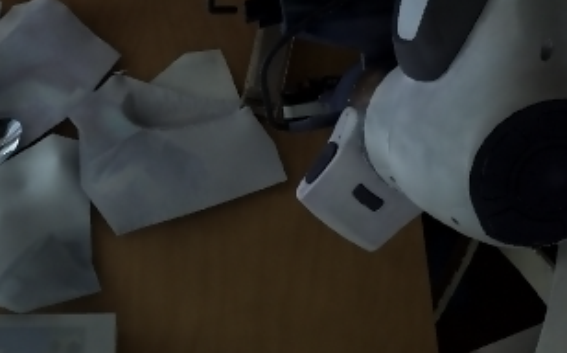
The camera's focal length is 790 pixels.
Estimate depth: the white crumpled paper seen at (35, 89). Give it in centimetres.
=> 68.7 cm
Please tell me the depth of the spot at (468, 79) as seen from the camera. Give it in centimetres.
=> 36.7 cm
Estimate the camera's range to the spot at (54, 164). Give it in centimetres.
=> 65.0 cm
